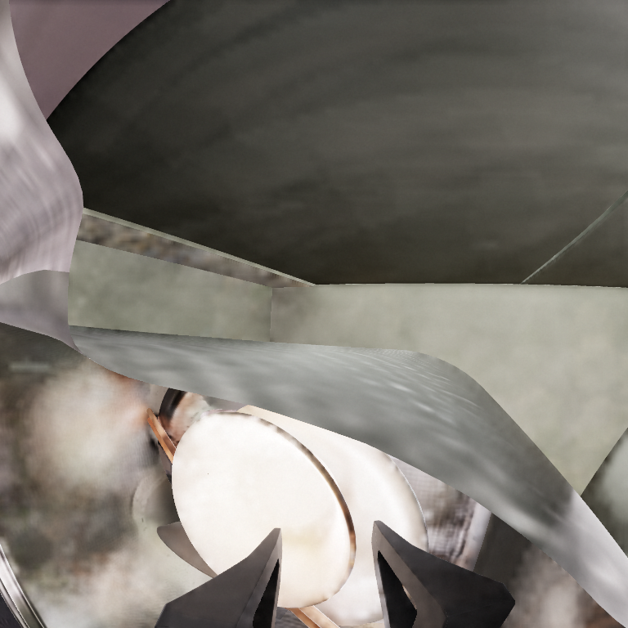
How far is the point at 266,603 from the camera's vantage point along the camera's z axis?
0.08 metres

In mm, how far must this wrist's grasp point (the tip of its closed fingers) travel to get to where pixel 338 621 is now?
93

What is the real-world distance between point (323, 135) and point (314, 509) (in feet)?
0.71

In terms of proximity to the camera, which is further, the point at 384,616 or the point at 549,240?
the point at 549,240

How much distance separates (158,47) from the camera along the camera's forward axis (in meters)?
0.08

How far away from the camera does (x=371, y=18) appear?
2.97 inches

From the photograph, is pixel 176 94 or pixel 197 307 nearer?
pixel 176 94

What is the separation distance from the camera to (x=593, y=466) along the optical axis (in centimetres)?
44.5

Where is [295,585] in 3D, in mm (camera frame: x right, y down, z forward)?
(-10, 147, 127)

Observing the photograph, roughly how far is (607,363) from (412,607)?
69.6cm

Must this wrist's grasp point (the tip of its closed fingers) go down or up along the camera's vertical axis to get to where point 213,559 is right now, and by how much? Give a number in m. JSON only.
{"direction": "down", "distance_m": 0.052}

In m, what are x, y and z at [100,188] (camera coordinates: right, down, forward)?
(-0.179, -0.106, 0.210)

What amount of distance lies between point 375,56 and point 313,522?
9.32 inches

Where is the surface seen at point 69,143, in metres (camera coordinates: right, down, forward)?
(-0.155, -0.108, 0.138)

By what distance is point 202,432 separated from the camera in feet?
0.51

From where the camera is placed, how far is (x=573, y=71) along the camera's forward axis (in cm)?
7.1

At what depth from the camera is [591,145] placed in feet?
0.37

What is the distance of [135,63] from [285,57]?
6.6 cm

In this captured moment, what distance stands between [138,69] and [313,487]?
9.12 inches

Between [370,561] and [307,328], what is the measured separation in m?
0.62

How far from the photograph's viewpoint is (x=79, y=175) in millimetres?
181

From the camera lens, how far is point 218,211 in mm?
283

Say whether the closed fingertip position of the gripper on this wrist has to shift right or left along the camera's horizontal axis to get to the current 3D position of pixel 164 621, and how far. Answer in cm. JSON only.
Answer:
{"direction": "left", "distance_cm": 4.0}

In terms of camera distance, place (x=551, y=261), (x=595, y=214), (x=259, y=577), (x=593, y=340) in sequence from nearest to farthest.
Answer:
1. (x=259, y=577)
2. (x=595, y=214)
3. (x=551, y=261)
4. (x=593, y=340)

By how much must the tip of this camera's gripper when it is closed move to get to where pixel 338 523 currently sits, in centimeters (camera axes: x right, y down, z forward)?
(0.6, 0.9, 2.1)

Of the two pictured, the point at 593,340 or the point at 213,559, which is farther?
the point at 593,340

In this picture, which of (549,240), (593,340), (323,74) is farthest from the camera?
(593,340)
